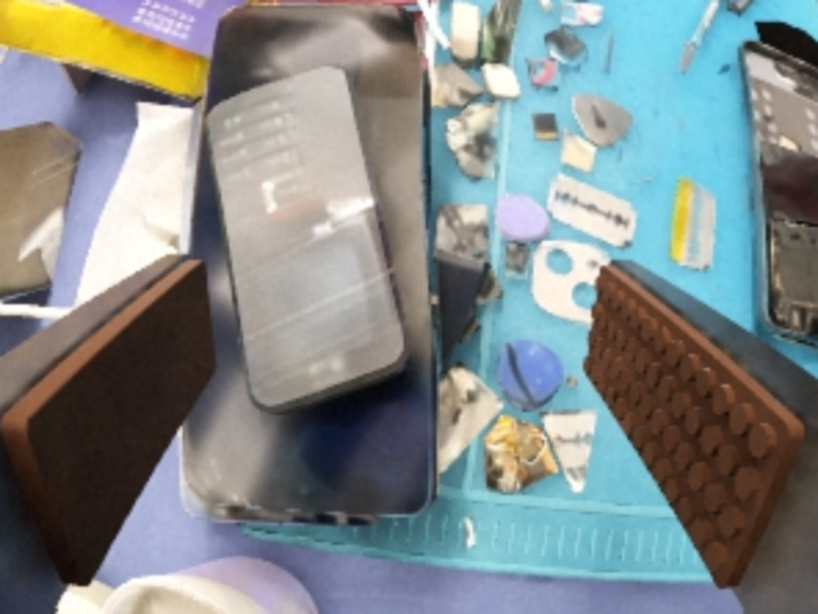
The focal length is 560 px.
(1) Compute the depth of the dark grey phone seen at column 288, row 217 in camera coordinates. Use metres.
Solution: 0.15 metres.
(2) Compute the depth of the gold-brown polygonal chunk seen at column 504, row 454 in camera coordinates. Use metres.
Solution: 0.21 metres.
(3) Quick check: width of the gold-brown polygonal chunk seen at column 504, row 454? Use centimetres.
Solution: 3 centimetres.
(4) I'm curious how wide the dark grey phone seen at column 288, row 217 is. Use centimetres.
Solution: 5 centimetres.
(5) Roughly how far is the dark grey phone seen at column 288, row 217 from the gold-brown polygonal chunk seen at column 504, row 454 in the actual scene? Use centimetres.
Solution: 12 centimetres.
